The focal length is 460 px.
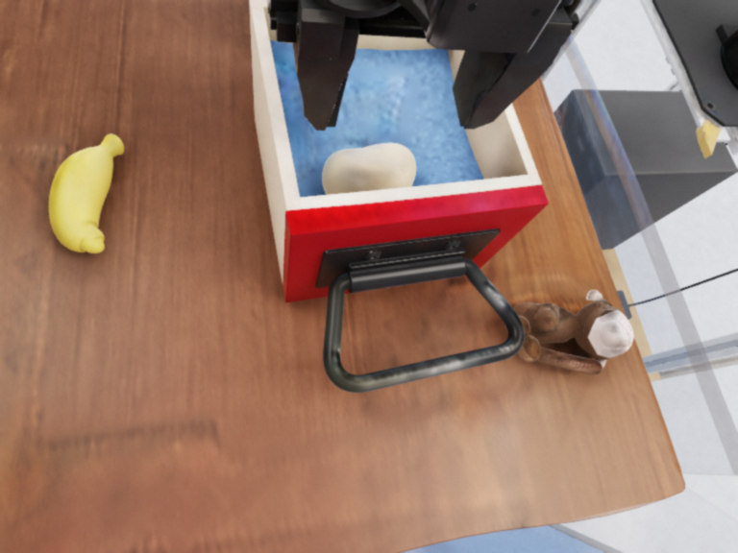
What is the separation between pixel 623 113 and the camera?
0.719 metres

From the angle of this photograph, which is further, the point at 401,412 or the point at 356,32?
the point at 401,412

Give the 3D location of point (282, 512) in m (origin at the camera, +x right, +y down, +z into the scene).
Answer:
(-0.041, 0.111, 0.216)

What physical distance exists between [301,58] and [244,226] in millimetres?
142

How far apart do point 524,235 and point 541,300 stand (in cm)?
4.5

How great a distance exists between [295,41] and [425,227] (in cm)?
8.9

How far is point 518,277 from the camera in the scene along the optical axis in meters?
0.287

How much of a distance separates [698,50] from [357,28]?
36.0 cm

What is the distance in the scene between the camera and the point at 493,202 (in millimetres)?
198

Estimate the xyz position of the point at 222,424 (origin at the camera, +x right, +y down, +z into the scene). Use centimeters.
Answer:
(-7.2, 7.3, 22.5)

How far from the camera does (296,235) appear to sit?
17.6 centimetres

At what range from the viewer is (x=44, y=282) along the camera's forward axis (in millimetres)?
233

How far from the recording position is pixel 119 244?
247 mm

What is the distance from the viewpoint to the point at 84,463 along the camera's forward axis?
0.683 ft

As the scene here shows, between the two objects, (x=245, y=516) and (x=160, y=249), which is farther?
(x=160, y=249)

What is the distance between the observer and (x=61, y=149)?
0.260 m

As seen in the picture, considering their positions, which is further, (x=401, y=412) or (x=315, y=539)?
(x=401, y=412)

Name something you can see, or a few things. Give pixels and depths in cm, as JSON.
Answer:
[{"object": "yellow banana", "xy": [76, 210], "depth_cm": 22.7}, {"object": "open drawer", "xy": [407, 233], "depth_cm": 19.9}, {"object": "brown monkey", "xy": [599, 322], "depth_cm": 24.6}]
